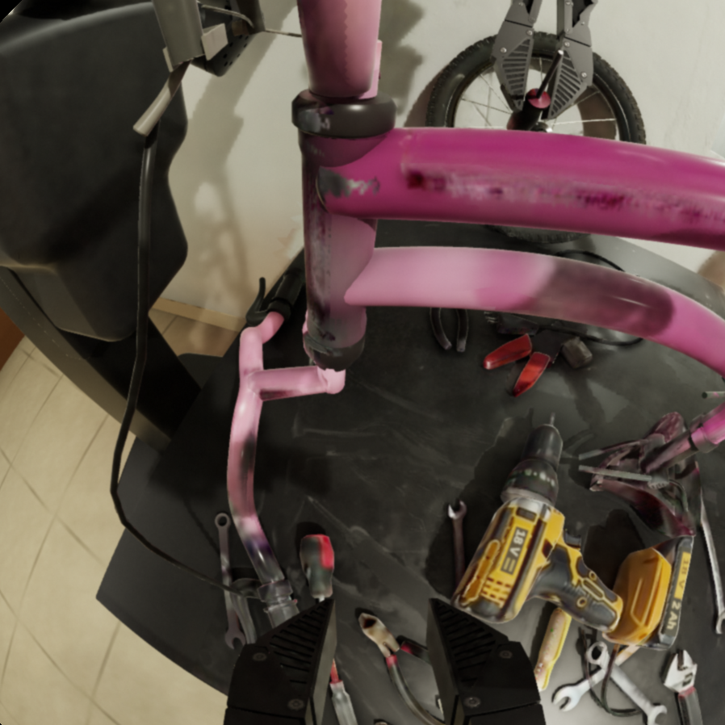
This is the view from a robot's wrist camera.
<question>distance the red handled wire stripper at <547, 346> and the point at <457, 387>
1) 279 mm
2) 137 mm</question>
<answer>2</answer>
<question>From the camera, how far is the red handled wire stripper at <547, 346>?
1) 790 mm
2) 414 mm</question>
<answer>2</answer>
<question>Check if the point at <457, 387> is closer to camera than the yellow cordless drill at <517, 556>.
1) No
2) Yes</question>
<answer>1</answer>
<question>Okay, the side cutters at <367, 621> versus the point at <319, 688>: which one's closer to the camera?
1) the point at <319, 688>
2) the side cutters at <367, 621></question>
<answer>1</answer>
<question>How long would a straight line from the side cutters at <367, 621> to the point at <576, 353> be?
1) 268 mm
2) 589 mm
3) 397 mm</question>
<answer>3</answer>
<question>In the actual world, the point at <144, 277> is how far from the point at <309, 254>?
1) 86 mm
2) 55 mm</question>
<answer>1</answer>
<question>Work out which of the pink bike at <577, 189> and the point at <718, 545> is closer to the camera.
1) the pink bike at <577, 189>
2) the point at <718, 545></question>
<answer>1</answer>
<question>Estimate depth: the point at <576, 353>.
1) 1506 mm
2) 209 mm
3) 404 mm
4) 780 mm</question>
<answer>3</answer>
